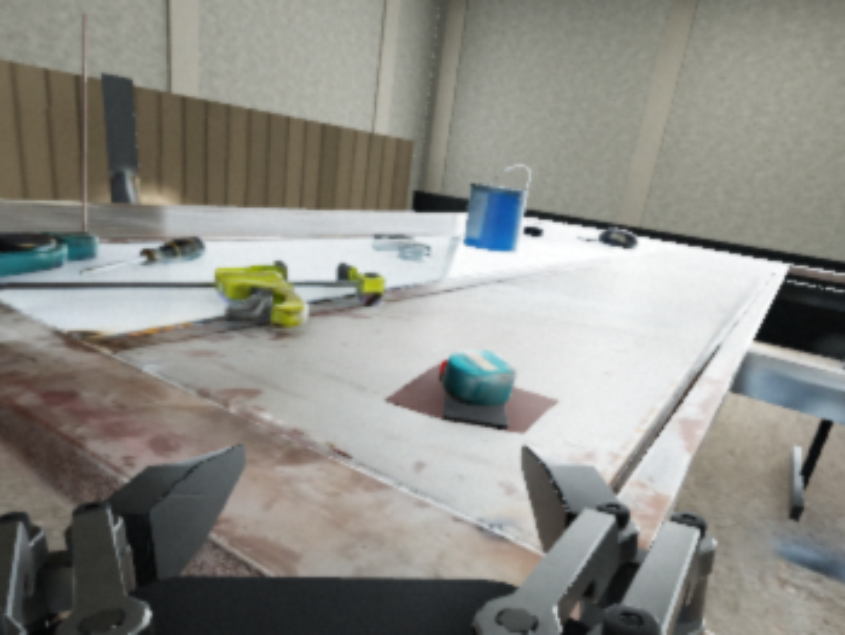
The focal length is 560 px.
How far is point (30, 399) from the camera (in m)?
0.39
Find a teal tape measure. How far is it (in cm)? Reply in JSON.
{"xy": [491, 370], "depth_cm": 46.1}
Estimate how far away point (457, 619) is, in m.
0.08
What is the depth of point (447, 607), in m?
0.08
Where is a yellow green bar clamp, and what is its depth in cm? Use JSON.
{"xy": [261, 293], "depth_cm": 66.2}
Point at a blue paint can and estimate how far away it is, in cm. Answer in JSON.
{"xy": [484, 223], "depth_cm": 151.4}
